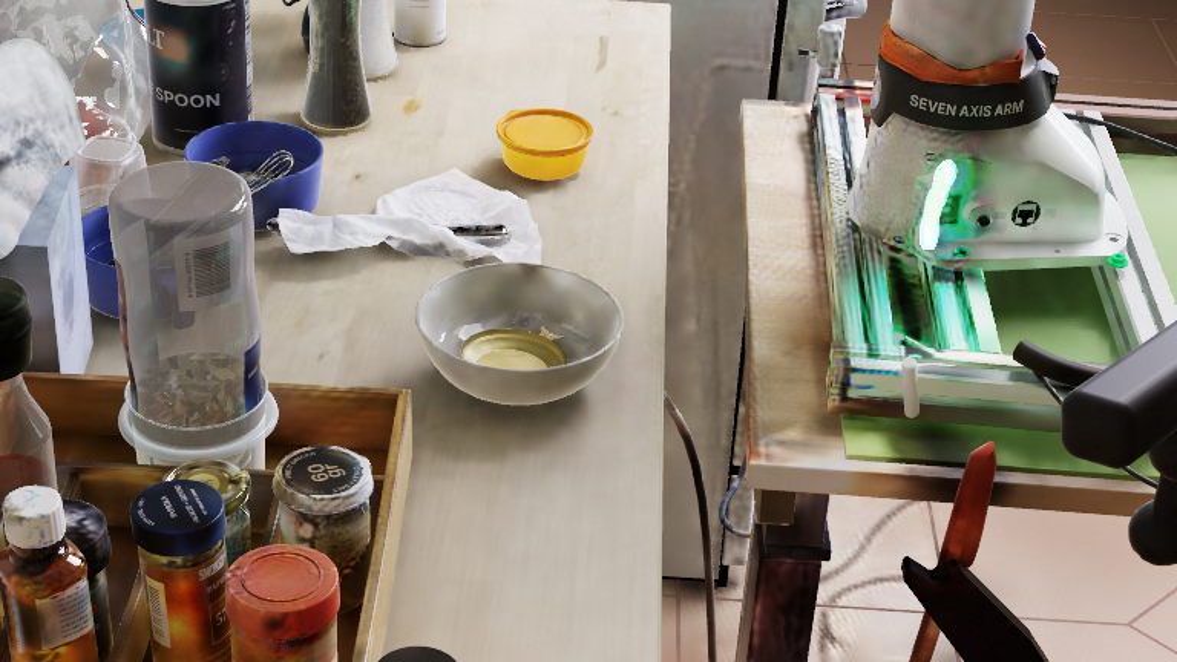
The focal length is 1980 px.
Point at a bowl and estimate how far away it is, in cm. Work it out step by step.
Pixel: (563, 311)
Opposite edges: (418, 333), (621, 333)
Apparent span = 621 − 418 = 203 px
True span ≈ 13.7 cm
Depth = focal length × true span / apparent span = 1980 × 13.7 / 203 = 133.6 cm
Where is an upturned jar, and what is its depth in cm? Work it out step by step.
Pixel: (166, 222)
Opposite edges: (176, 161), (198, 427)
Apparent span = √((198 − 176)² + (427 − 161)²) = 267 px
True span ≈ 15.7 cm
Depth = focal length × true span / apparent span = 1980 × 15.7 / 267 = 116.4 cm
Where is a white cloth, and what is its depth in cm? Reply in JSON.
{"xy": [451, 201], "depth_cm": 159.3}
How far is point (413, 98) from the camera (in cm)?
175.8
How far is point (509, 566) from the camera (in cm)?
119.9
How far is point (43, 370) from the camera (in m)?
1.269
